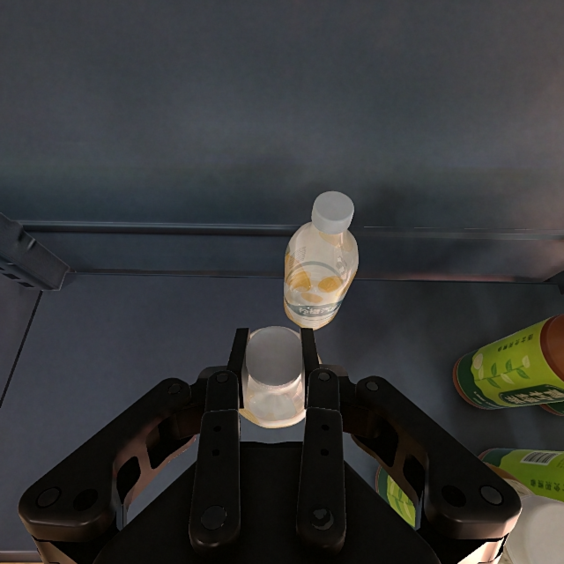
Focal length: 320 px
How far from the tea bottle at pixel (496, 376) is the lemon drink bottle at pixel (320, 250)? 8.2 inches
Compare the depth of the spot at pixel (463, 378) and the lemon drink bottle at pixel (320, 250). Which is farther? the spot at pixel (463, 378)
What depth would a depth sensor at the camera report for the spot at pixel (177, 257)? 16.4 inches
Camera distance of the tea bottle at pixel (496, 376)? 11.9 inches
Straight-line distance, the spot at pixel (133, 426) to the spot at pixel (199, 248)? 12.0 inches
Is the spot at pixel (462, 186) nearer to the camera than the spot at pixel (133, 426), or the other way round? the spot at pixel (133, 426)
